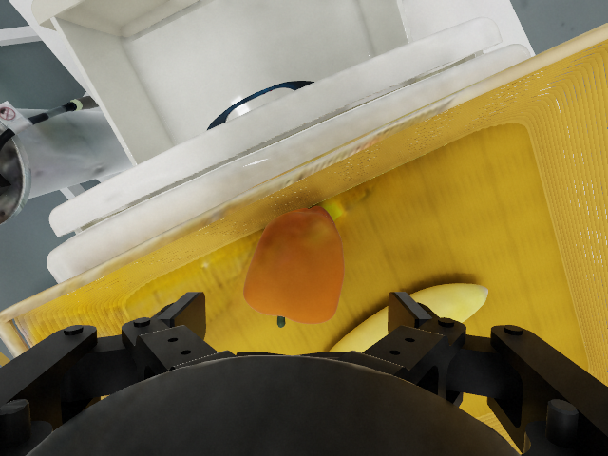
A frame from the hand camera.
**How wide is the orange bell pepper where the fingers would close on it? Answer in a sentence.**
From the image, the width of the orange bell pepper is estimated at 6.3 centimetres.

**Please report the distance between the lens and the orange bell pepper. Answer in a sentence.**
The depth of the orange bell pepper is 21.6 centimetres.

